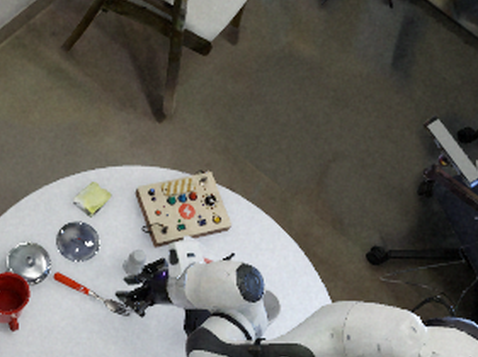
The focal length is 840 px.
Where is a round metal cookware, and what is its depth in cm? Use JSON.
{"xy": [34, 266], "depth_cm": 181.8}
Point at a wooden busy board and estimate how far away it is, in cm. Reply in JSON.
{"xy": [174, 209], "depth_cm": 197.9}
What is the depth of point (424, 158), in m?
3.24
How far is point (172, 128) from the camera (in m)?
3.01
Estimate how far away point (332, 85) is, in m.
3.30
